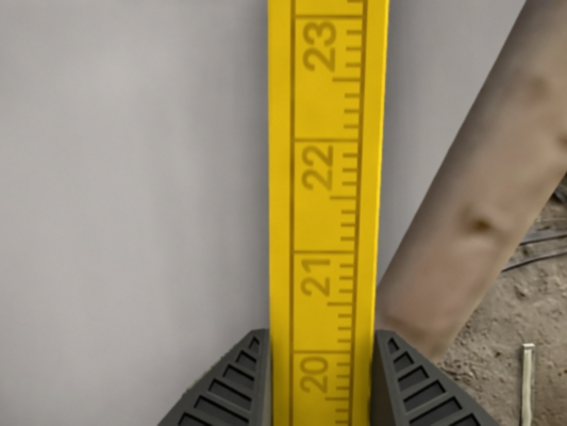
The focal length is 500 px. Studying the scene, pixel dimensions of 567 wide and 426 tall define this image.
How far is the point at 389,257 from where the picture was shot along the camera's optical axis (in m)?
0.141

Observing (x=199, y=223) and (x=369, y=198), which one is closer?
(x=369, y=198)

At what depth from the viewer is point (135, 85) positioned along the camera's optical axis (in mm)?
135

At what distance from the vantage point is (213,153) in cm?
13.8

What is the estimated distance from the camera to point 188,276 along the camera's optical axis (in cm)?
14.5

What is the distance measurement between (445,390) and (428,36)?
0.085 metres

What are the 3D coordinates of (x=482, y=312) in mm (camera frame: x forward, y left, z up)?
(890, -359, -179)

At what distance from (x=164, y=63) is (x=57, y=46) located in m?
0.027

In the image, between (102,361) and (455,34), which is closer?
(455,34)

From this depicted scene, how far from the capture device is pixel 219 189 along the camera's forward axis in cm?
14.0

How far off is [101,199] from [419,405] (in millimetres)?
98

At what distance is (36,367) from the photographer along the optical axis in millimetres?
149

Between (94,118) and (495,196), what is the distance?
117 mm

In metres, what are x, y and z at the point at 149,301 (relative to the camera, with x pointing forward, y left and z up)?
(0.147, 0.039, -0.026)

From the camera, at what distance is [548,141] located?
143 mm

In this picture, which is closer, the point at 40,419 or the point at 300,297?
the point at 300,297

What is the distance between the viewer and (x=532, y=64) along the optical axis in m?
0.139
